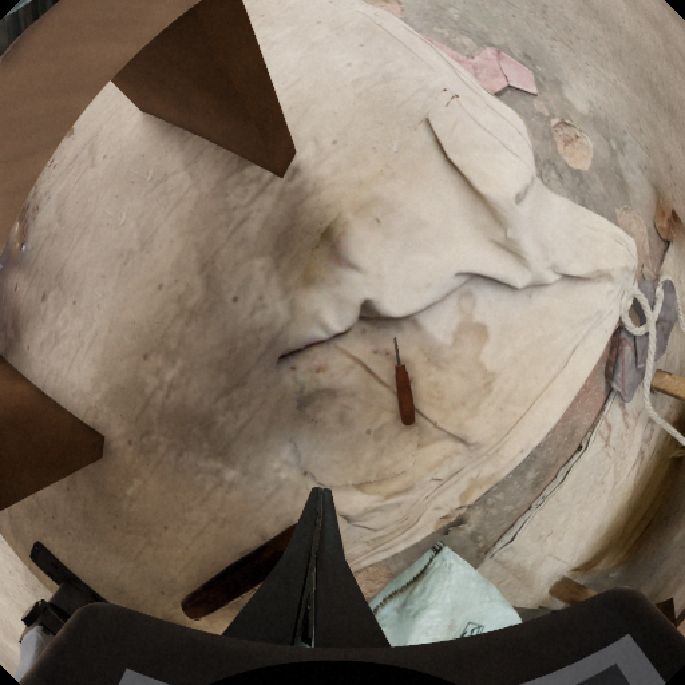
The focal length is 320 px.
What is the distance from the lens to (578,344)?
289 mm

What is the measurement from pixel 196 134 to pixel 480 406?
14.65 inches

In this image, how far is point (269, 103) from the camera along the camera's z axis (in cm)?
16.2

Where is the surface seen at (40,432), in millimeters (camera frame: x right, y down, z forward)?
(-275, 82, 196)

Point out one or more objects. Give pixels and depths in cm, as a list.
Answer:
- flat pink scrap (505,74): 25.8 cm

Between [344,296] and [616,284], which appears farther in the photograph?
[616,284]

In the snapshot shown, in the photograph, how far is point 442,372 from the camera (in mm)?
286

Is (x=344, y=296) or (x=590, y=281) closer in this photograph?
(x=344, y=296)

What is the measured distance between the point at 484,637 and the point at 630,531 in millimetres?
727

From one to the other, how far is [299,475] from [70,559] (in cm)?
39.5

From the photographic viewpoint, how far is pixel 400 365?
10.69 inches

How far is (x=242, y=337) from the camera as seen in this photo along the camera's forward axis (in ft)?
0.847

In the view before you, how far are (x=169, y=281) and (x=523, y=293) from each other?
12.71 inches

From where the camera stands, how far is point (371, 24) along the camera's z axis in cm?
22.8

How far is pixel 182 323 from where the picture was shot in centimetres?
25.3

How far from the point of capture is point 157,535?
0.900 ft

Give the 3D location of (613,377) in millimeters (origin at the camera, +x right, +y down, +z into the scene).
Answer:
(326, 43, 293)
